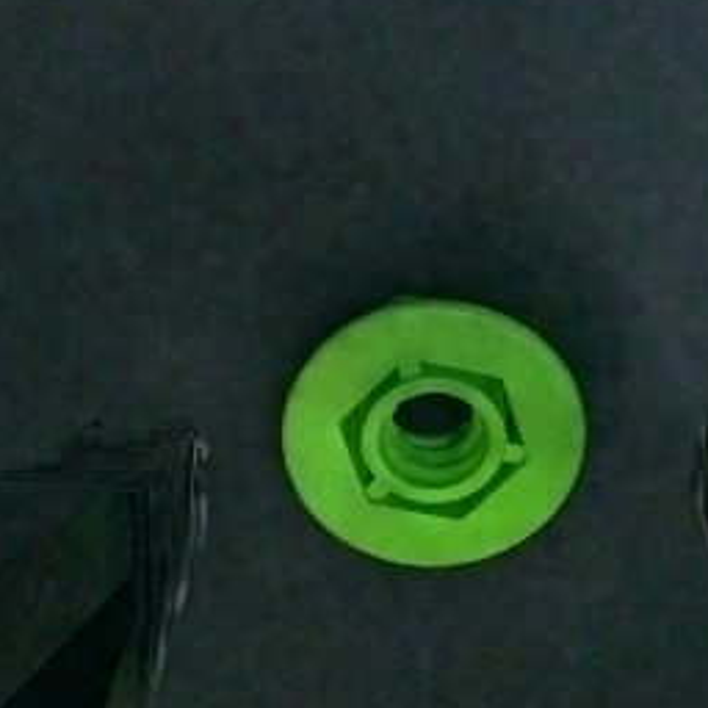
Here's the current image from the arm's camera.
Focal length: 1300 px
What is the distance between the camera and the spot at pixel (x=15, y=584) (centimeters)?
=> 9 cm
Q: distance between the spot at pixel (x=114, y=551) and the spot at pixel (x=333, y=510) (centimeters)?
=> 4 cm
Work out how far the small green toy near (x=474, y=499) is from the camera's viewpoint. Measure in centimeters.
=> 16 cm
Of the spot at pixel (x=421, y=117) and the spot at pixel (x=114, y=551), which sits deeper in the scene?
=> the spot at pixel (x=421, y=117)
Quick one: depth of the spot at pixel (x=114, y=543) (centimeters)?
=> 11 cm
